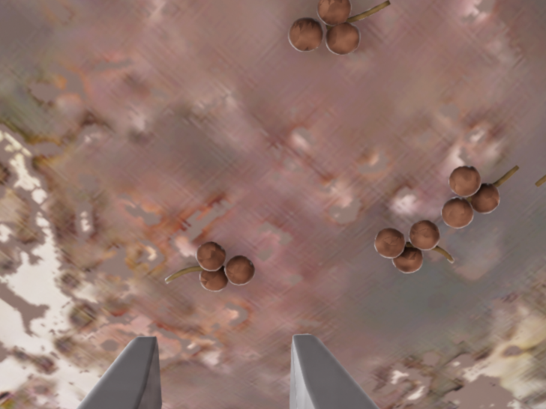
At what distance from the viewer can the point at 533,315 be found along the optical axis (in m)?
0.152

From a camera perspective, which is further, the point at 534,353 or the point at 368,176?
the point at 534,353

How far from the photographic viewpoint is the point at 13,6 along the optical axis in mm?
120

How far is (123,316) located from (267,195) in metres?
0.036

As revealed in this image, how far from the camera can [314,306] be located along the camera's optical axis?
142 millimetres

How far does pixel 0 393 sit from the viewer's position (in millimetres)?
162

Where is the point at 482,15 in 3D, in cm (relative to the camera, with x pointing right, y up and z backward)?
(2.9, 2.6, -12.0)

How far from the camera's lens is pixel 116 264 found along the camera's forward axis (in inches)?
5.49

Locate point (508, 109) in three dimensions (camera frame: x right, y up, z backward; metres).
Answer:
(0.034, 0.014, -0.127)

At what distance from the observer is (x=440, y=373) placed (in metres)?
0.158

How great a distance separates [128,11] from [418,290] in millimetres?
64

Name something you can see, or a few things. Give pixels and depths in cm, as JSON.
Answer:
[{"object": "round brown ball", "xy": [234, 270], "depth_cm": 13.4}]

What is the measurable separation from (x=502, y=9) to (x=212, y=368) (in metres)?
0.078

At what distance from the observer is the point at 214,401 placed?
0.524 ft

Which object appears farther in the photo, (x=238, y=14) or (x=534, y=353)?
(x=534, y=353)

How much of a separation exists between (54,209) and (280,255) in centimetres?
3.6

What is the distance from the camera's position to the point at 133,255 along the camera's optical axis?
0.138 meters

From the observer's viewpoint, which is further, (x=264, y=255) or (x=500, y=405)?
(x=500, y=405)
